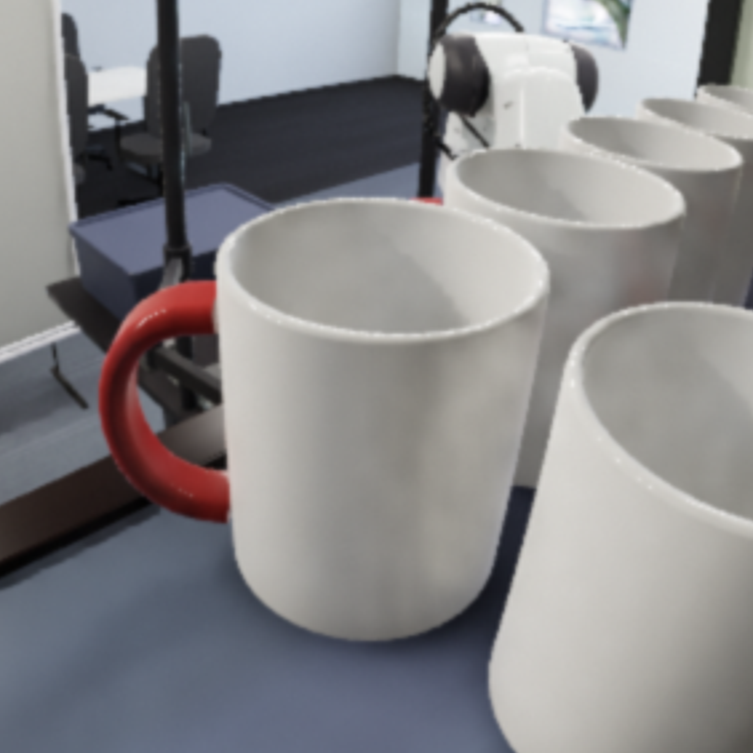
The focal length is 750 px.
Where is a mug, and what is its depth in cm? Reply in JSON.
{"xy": [345, 409], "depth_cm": 15.6}
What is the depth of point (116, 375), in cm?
19.1
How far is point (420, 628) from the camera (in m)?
0.192
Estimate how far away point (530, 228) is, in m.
0.210
